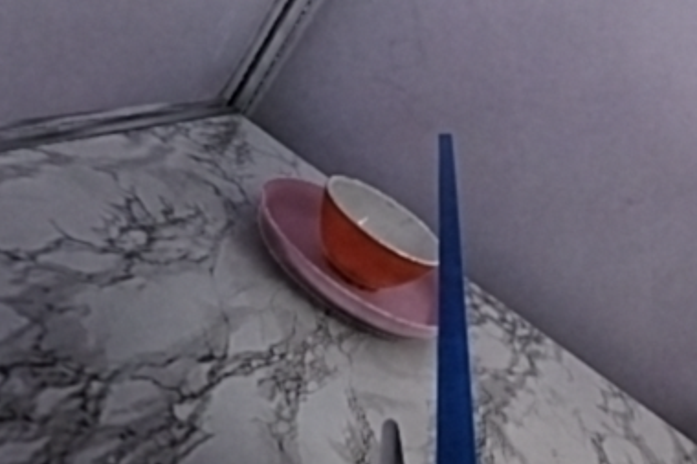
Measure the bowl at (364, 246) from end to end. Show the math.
Physical size ~ 10.1 cm
Edges: (319, 215), (430, 271)
Size in pixels = sqrt((430 - 319)**2 + (271 - 215)**2) = 124 px
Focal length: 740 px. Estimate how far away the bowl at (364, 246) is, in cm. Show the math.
Distance = focal length * physical size / size in pixels = 740 * 10.1 / 124 = 60.3 cm
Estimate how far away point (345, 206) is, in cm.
65.2
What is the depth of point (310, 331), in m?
0.521
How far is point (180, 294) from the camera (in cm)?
46.0
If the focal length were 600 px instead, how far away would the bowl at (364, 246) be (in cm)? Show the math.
Distance = focal length * physical size / size in pixels = 600 * 10.1 / 124 = 48.9 cm
